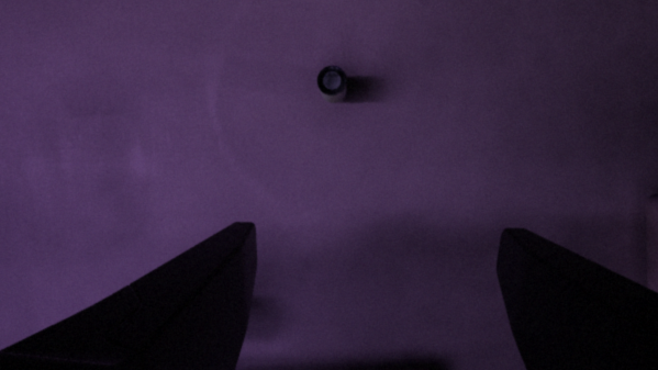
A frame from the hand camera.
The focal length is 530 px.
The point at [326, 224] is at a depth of one hundred fifty-eight millimetres.
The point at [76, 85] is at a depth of one hundred fifty-eight millimetres.
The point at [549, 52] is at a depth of one hundred fifty-three millimetres.
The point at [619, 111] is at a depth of one hundred fifty-three millimetres.
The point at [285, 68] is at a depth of one hundred fifty-six millimetres.
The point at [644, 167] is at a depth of one hundred fifty-four millimetres.
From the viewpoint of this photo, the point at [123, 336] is sixty-one millimetres away.
